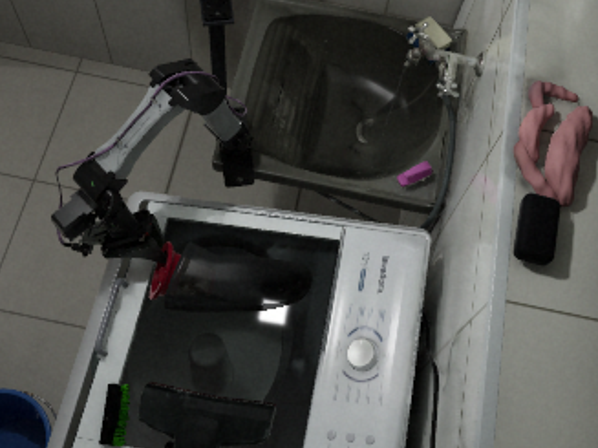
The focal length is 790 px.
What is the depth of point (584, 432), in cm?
111.5
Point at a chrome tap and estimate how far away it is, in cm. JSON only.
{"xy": [427, 52], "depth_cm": 168.5}
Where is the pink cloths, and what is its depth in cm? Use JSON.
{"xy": [573, 128], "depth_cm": 128.8}
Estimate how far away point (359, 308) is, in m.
1.54
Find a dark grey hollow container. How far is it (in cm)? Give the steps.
Pixel: (269, 286)
Endpoints: (171, 274), (301, 299)
Size in pixels = √((301 − 171)² + (299 − 274)²) = 132 px
True size ≈ 25.2 cm
Depth = focal length × true size / size in pixels = 790 × 25.2 / 132 = 150.8 cm
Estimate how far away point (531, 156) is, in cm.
129.1
